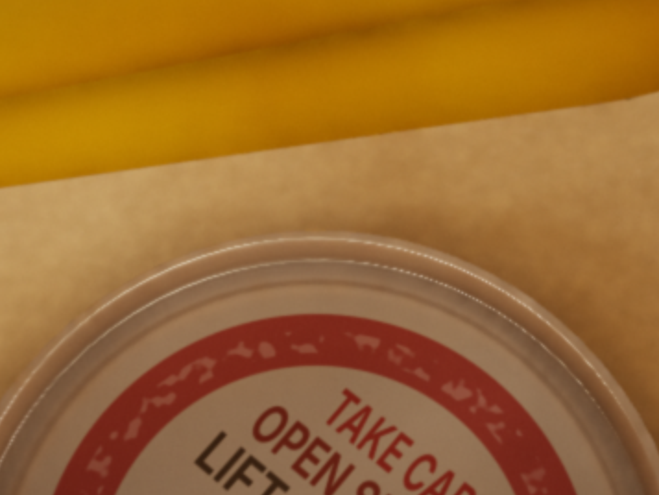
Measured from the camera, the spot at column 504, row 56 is 186mm away.
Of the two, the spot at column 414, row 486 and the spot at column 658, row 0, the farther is the spot at column 658, row 0.
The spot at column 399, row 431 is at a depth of 131mm.
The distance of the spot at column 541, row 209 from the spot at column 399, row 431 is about 52mm.
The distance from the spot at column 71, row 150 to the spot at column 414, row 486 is 78mm.
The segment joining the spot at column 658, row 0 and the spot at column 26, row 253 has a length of 101mm.
